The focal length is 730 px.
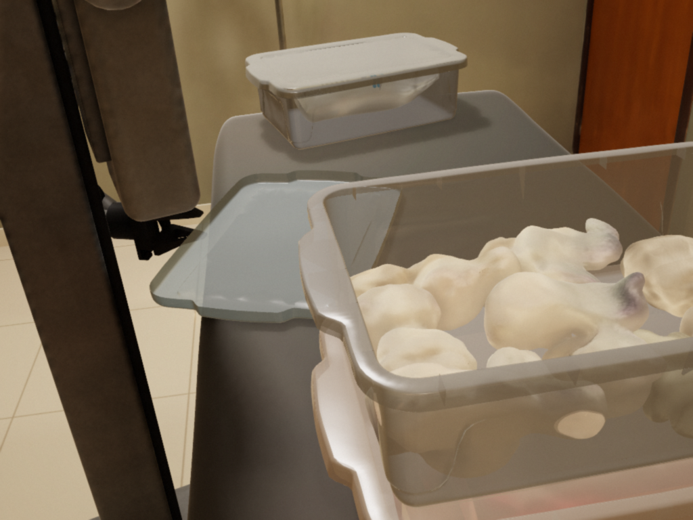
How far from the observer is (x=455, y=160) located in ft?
4.17

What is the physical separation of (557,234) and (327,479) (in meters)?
0.29

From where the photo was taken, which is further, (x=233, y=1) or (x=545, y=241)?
(x=233, y=1)

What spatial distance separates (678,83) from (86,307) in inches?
77.27

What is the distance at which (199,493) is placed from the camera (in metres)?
0.66

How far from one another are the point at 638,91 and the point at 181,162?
6.729ft

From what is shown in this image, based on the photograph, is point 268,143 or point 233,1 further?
point 233,1

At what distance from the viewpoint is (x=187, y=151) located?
0.85m

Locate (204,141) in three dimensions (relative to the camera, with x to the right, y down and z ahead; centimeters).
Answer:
(-55.1, -45.7, 281.1)

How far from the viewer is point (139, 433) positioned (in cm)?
104.0

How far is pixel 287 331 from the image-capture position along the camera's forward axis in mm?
853

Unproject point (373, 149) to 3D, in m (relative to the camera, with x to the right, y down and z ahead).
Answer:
(0.049, -0.203, 1.339)

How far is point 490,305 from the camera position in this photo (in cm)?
53.7

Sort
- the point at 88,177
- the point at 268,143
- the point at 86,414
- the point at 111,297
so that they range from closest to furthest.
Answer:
the point at 88,177 → the point at 111,297 → the point at 86,414 → the point at 268,143

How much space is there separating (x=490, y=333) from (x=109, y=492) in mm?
752

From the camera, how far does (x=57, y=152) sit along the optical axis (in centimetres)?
82.5

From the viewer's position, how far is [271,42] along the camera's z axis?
2663mm
